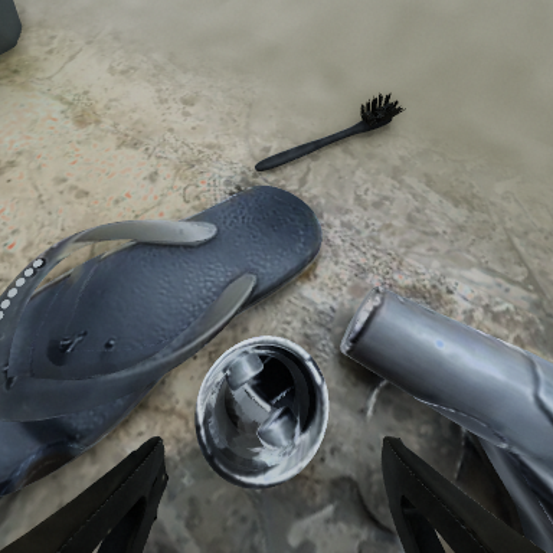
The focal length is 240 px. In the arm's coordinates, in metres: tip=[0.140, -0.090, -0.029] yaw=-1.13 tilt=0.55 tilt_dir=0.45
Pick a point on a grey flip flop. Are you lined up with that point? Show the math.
Grey flip flop: pixel (45, 376)
Spot straight below the gripper: (273, 424)
Error right in the image ≈ -0.144 m
Error up in the image ≈ 0.020 m
Image right, in the arm's axes = (cos(yaw), sin(yaw)) = (cos(-1.13), sin(-1.13)) = (0.427, -0.904)
Image up, in the arm's axes = (-sin(yaw), cos(yaw)) = (0.904, 0.427)
Move = error right × image right + error up × image up = -0.144 × (0.427, -0.904) + 0.020 × (0.904, 0.427) = (-0.043, 0.139) m
New position = tip + move = (0.140, -0.090) + (-0.043, 0.139) = (0.097, 0.049) m
Length of the move = √((-0.043)² + 0.139²) = 0.145 m
Lined up (within 0.02 m)? 0.145 ≥ 0.02, so no
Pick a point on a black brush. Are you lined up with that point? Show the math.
Black brush: pixel (375, 120)
Spot straight below the gripper: (273, 424)
Error right in the image ≈ 0.089 m
Error up in the image ≈ 0.226 m
Image right, in the arm's axes = (cos(yaw), sin(yaw)) = (cos(-1.13), sin(-1.13)) = (0.427, -0.904)
Image up, in the arm's axes = (-sin(yaw), cos(yaw)) = (0.904, 0.427)
Move = error right × image right + error up × image up = 0.089 × (0.427, -0.904) + 0.226 × (0.904, 0.427) = (0.242, 0.016) m
New position = tip + move = (0.140, -0.090) + (0.242, 0.016) = (0.382, -0.074) m
Length of the move = √(0.242² + 0.016²) = 0.243 m
Lined up (within 0.02 m)? 0.243 ≥ 0.02, so no
